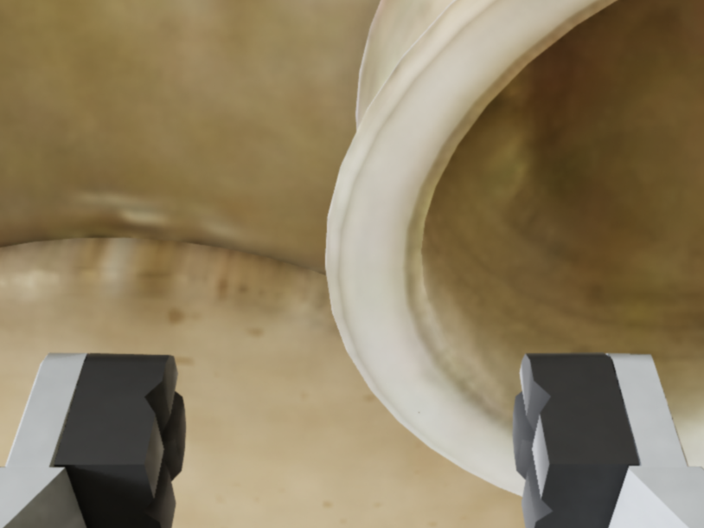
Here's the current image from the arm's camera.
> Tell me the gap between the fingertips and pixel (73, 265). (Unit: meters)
around 0.128 meters
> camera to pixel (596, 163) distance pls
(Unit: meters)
around 0.194 meters
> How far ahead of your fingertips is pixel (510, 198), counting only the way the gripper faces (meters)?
around 0.074 meters
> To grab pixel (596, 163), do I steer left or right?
right
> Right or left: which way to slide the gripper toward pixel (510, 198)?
right
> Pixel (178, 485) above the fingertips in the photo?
no
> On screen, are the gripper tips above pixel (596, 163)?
no
